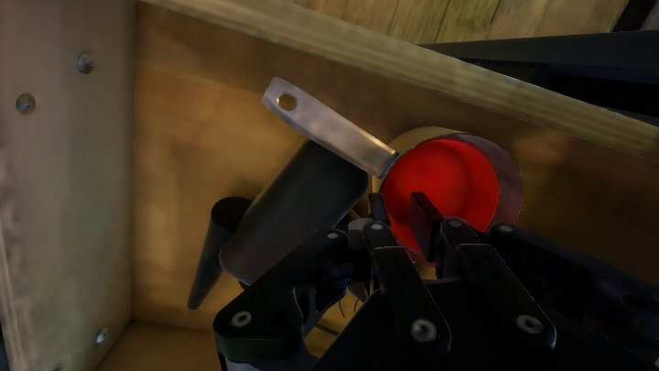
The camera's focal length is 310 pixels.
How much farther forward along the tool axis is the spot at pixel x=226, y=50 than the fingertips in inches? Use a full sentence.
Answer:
To be level with the spot at pixel x=226, y=50, the gripper must still advance 1.7 inches.
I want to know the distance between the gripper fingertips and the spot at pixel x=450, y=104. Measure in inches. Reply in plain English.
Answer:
Distance from the fingertips to the spot at pixel x=450, y=104: 3.2 inches.
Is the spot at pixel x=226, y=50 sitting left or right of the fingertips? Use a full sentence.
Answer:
Horizontally, the spot at pixel x=226, y=50 is offset from the gripper to the left.
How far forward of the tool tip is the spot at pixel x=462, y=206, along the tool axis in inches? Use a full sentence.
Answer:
The remaining forward travel before the fingers are even with the spot at pixel x=462, y=206 is 1.4 inches.
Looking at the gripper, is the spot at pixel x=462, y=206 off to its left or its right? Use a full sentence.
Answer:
With the gripper as reference, the spot at pixel x=462, y=206 sits to the right.
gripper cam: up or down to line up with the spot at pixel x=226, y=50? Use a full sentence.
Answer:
For pointing at the spot at pixel x=226, y=50, the required shift in the wrist image is up.
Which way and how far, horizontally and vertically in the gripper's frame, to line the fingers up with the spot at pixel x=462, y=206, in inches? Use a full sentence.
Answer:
The in-plane displacement from the gripper axis to the spot at pixel x=462, y=206 amounts to 2.1 inches right and 0.7 inches down.
